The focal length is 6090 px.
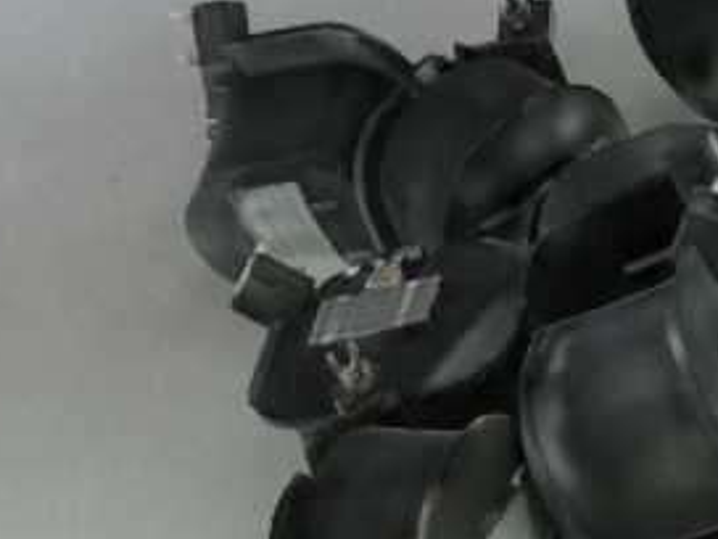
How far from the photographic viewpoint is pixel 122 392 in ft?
2.580

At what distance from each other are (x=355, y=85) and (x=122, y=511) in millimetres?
62

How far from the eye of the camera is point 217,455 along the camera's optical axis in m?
0.765

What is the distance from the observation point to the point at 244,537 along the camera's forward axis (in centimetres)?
74.7

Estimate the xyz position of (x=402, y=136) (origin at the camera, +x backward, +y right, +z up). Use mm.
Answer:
(-752, 5, 16)

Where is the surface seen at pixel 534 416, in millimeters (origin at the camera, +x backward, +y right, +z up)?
(-693, 20, -17)

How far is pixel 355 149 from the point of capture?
766 mm

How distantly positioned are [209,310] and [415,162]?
0.182ft

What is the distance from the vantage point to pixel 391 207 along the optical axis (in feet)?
2.478

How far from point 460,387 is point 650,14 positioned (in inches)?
2.79

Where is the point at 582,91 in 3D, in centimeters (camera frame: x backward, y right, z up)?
(-74.6, 2.7, 2.2)

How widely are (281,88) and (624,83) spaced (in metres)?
0.050

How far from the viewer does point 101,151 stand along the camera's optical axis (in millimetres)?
840

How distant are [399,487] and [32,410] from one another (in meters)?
0.116

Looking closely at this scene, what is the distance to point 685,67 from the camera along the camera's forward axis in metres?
0.762

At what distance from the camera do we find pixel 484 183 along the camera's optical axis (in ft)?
2.434

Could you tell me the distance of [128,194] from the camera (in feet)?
2.715

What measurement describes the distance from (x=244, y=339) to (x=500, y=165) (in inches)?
2.27
